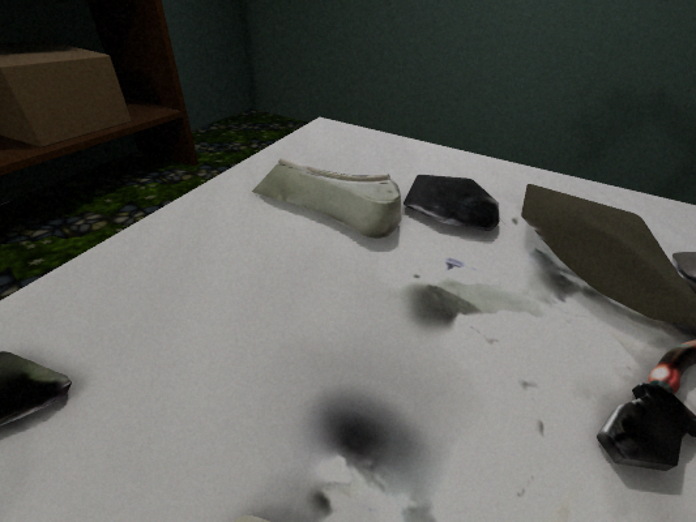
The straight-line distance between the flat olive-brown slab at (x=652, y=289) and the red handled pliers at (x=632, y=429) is 0.152 m.
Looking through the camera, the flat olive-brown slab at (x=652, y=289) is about 0.259 m away.
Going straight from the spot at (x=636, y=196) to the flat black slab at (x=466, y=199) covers 0.320 m.
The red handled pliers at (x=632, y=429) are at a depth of 0.173 m.
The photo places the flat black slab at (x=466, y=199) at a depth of 0.380 m.
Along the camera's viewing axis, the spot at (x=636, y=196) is 0.463 m out.
